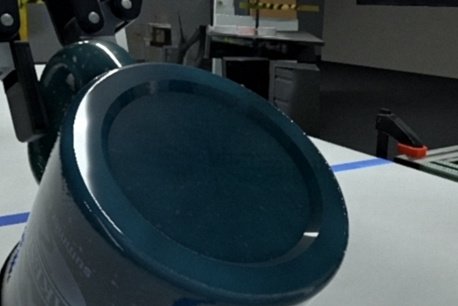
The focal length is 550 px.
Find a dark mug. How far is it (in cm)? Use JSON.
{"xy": [141, 273], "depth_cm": 13.4}
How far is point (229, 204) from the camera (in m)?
0.163
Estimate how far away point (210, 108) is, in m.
0.194
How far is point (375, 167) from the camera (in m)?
0.666
